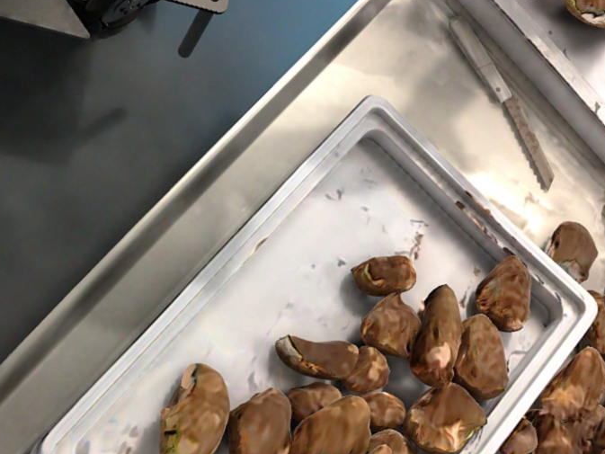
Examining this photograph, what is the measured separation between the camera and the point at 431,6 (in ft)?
4.420

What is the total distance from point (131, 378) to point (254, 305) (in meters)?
0.136

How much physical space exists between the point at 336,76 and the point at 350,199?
0.127 metres

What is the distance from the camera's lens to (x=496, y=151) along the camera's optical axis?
1.326 meters

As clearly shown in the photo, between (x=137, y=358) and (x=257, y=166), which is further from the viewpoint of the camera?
(x=257, y=166)

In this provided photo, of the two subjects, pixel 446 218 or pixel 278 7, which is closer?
pixel 446 218

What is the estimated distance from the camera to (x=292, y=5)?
2189 millimetres

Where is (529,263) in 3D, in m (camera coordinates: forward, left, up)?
(1.264, -0.213, -0.034)

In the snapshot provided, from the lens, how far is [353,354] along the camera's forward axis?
46.04 inches

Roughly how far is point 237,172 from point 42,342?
0.239 m

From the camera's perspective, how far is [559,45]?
1365 millimetres

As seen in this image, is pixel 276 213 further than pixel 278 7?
No

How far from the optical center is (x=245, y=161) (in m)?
1.242

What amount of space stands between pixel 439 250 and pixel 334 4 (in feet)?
3.368

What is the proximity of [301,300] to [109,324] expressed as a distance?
171 millimetres

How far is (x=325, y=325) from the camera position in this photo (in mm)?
1206

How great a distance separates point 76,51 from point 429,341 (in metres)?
1.047

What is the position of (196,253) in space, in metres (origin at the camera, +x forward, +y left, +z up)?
(1.204, 0.094, -0.023)

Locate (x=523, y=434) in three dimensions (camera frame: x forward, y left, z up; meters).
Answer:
(1.225, -0.201, -0.189)

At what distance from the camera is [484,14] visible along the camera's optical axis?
52.86 inches

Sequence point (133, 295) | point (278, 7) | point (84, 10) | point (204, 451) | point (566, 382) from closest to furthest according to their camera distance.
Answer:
point (204, 451) → point (133, 295) → point (566, 382) → point (84, 10) → point (278, 7)

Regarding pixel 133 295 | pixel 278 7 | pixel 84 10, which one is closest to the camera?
pixel 133 295

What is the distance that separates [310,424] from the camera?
113.6cm
